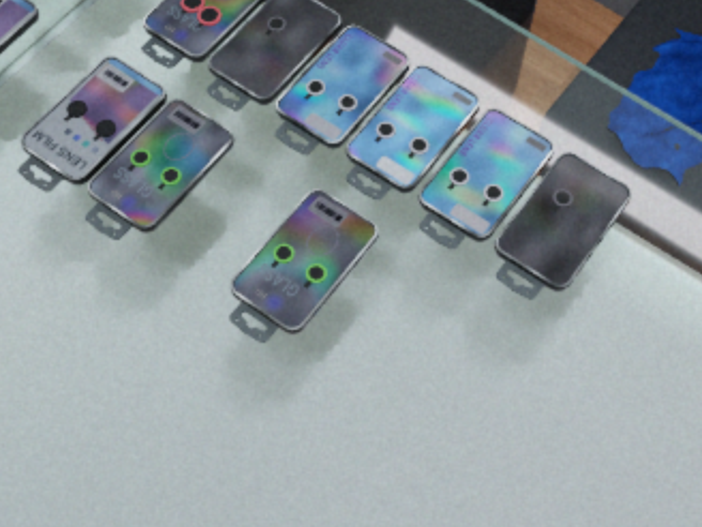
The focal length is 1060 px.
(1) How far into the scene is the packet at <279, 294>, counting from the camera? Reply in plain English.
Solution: Looking through the camera, the packet at <279, 294> is about 65.7cm away.
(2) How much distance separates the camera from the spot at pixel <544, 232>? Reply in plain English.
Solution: The spot at pixel <544, 232> has a depth from the camera of 67.7cm.
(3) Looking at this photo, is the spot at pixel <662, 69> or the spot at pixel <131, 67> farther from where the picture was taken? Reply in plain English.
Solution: Looking at the spot at pixel <662, 69> and the spot at pixel <131, 67>, the one further back is the spot at pixel <662, 69>.
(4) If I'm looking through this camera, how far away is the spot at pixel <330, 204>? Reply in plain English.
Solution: Seen from the camera, the spot at pixel <330, 204> lies at a depth of 68.6cm.
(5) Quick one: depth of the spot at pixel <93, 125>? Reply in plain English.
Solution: In this image, the depth of the spot at pixel <93, 125> is roughly 71.3cm.
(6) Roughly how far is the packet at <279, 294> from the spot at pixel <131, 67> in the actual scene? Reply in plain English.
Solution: Taking depth into account, the packet at <279, 294> and the spot at pixel <131, 67> are 20.2cm apart.
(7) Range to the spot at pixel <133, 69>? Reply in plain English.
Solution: The camera is separated from the spot at pixel <133, 69> by 73.2cm.
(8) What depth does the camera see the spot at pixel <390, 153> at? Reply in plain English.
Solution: In this image, the depth of the spot at pixel <390, 153> is roughly 70.4cm.
